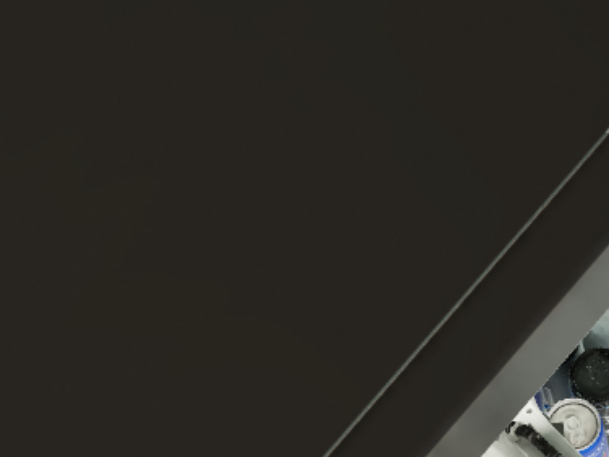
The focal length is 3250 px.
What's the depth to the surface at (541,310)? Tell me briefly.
The surface at (541,310) sits about 2.26 m away.
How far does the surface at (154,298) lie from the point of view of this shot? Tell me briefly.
The camera is 2.31 m from the surface at (154,298).
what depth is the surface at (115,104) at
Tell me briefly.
Maybe 2.38 m.
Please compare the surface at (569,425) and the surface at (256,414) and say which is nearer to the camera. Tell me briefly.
The closer one is the surface at (256,414).
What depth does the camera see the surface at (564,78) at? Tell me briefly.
Somewhere near 2.33 m.
